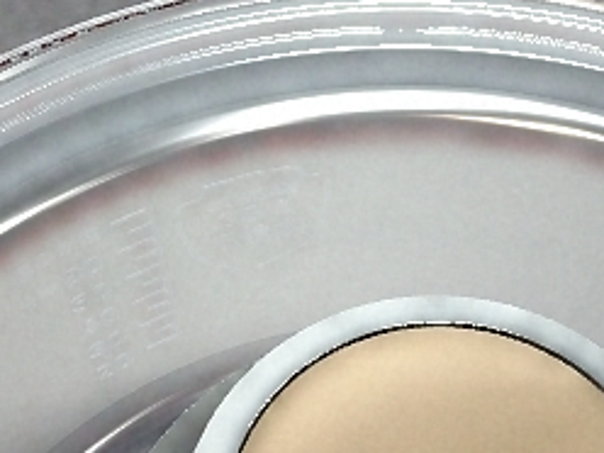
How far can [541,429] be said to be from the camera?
0.101 m

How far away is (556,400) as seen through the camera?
10.3 centimetres

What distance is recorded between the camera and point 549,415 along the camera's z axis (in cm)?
10.2

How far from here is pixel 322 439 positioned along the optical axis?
0.102 metres

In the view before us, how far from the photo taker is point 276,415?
10.5 centimetres

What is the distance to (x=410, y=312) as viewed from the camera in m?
0.110
